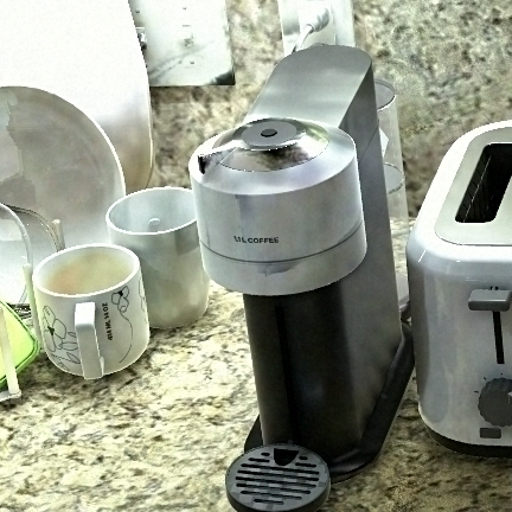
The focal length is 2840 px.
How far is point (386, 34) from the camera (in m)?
2.733
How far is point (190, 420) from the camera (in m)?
2.536
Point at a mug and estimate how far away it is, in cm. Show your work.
Position in the image: (78, 330)
Endpoints: (39, 320), (145, 302)
Span in pixels = √((145 - 39)² + (320 - 302)²) = 108 px
True span ≈ 9.9 cm
Distance = focal length · true span / span in pixels = 2840 · 9.9 / 108 = 260.3 cm
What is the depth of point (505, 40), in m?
2.700
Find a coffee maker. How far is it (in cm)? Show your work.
Position in the image: (314, 298)
Endpoints: (272, 70), (337, 483)
Span in pixels = √((337 - 272)² + (483 - 70)²) = 418 px
True span ≈ 35.9 cm
Distance = focal length · true span / span in pixels = 2840 · 35.9 / 418 = 243.9 cm
